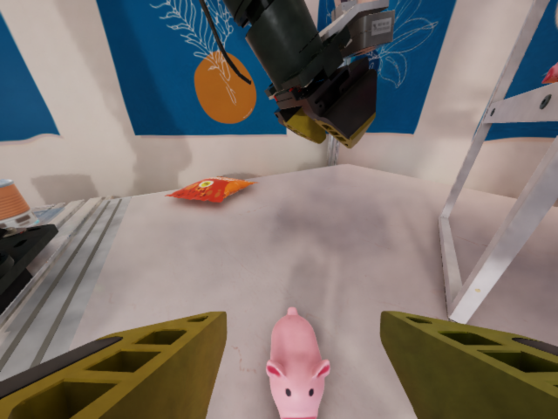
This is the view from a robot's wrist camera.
**In this picture, how far from the camera is the packet @ 221,185? Reply in plain English.**
The camera's distance to the packet @ 221,185 comes out to 37.1 centimetres.

**In this picture, how far from the camera is the pink plastic toy @ 293,357? Reply in plain English.**
The camera's distance to the pink plastic toy @ 293,357 comes out to 9.7 centimetres.

**In this picture, how far from the camera is the point at 83,106? Reply in plain English.**
The camera's distance to the point at 83,106 comes out to 35.7 centimetres.

**In this picture, how far from the camera is the furniture @ 526,223? Reply in plain English.**
The camera's distance to the furniture @ 526,223 comes out to 10.0 centimetres.

**In this picture, how far from the camera is the point at 306,253? Reply in plain English.**
The camera's distance to the point at 306,253 comes out to 21.8 centimetres.

**In this picture, how far from the camera is the point at 499,214? Reply in plain English.**
The camera's distance to the point at 499,214 comes out to 31.1 centimetres.

